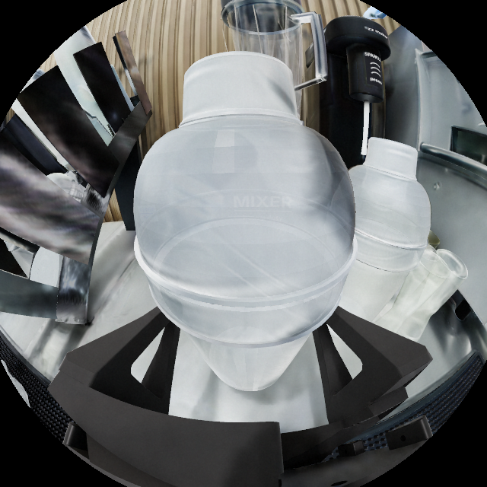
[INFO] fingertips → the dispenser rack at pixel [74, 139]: 27.2 cm
